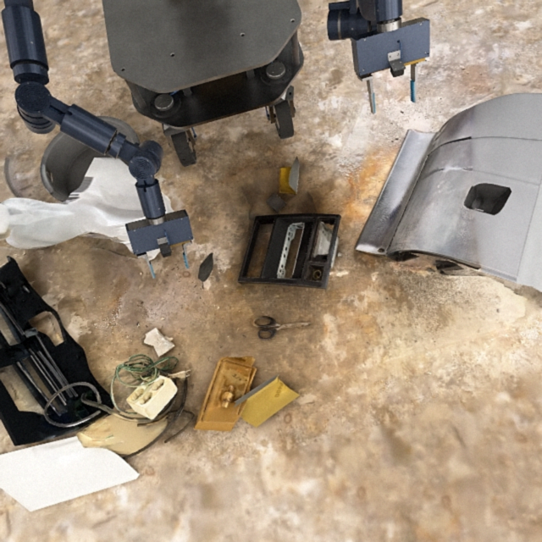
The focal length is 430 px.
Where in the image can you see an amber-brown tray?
(222, 393)

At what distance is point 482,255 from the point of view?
107.1cm

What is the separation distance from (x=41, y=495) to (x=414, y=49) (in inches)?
57.56

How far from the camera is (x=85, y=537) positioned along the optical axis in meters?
1.123

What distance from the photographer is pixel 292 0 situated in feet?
3.837

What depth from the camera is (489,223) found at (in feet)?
3.615

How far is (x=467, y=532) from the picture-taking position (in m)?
1.030

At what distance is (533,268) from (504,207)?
6.79 inches

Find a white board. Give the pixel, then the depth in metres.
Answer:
(43, 478), 1.180 metres

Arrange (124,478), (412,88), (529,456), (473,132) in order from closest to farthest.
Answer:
(412,88), (529,456), (124,478), (473,132)

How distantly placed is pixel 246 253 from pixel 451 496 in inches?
33.67

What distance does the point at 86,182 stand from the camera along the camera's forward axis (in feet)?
4.302

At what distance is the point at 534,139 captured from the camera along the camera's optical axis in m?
1.219

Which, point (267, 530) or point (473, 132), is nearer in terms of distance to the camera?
point (267, 530)

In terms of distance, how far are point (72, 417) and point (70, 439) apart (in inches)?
2.46

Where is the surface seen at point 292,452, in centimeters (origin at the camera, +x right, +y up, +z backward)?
(5.8, -48.4, -113.8)

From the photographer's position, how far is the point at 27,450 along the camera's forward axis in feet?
3.968

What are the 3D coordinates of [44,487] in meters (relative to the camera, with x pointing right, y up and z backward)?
(-0.621, -0.593, -1.171)

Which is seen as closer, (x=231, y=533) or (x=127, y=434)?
(x=231, y=533)
